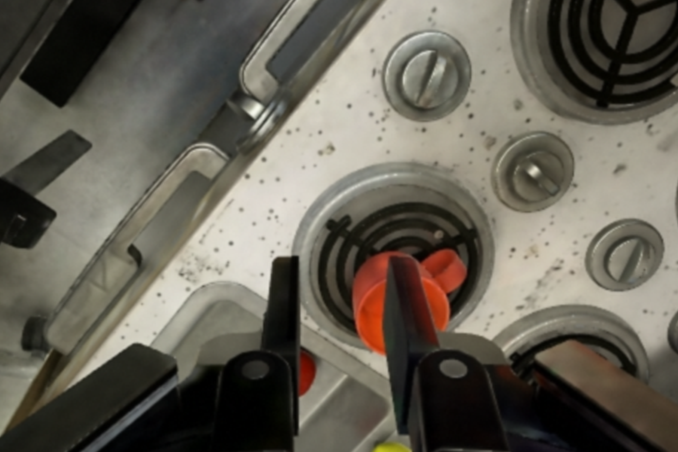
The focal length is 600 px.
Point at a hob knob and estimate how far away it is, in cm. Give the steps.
Position in the image: (425, 79)
Edges: (407, 99), (450, 56)
Apparent size = sqrt((450 - 407)**2 + (99 - 56)**2) = 61 px
Physical size ~ 3.4 cm
Depth = focal length * physical size / apparent size = 600 * 3.4 / 61 = 33.4 cm
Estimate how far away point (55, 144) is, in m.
0.372
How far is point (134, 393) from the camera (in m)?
0.087
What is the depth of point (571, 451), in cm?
9.3
